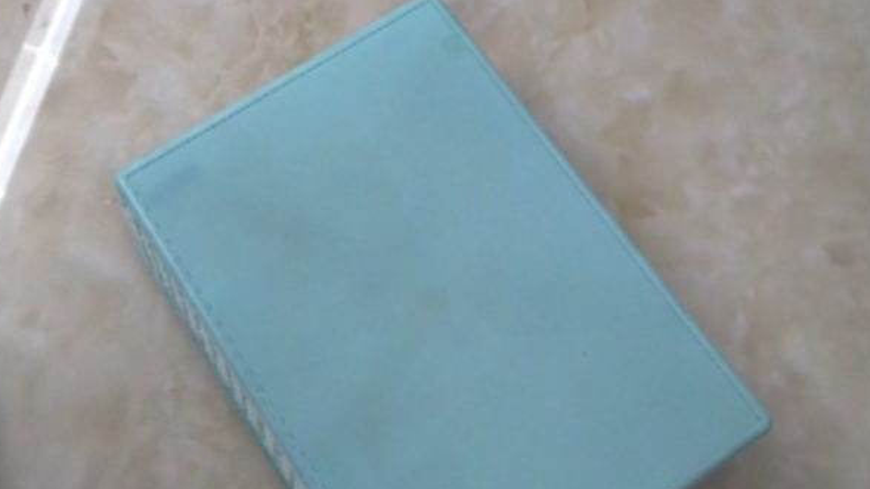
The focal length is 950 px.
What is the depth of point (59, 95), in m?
0.57
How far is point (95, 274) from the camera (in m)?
0.54
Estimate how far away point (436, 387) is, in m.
0.43
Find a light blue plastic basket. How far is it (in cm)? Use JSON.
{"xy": [486, 355], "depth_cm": 43.6}
